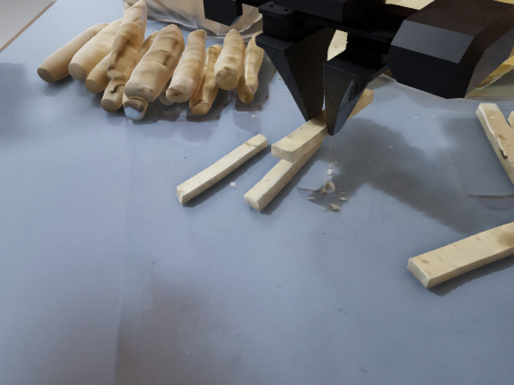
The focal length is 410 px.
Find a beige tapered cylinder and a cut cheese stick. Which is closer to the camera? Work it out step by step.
Beige tapered cylinder: pixel (122, 62), depth ≈ 43.6 cm
Cut cheese stick: pixel (295, 145), depth ≈ 28.4 cm
Compare the depths: 28.4 < 43.6
Closer: cut cheese stick
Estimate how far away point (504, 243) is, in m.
0.254
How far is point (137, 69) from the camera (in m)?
0.399
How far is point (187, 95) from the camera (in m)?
0.385
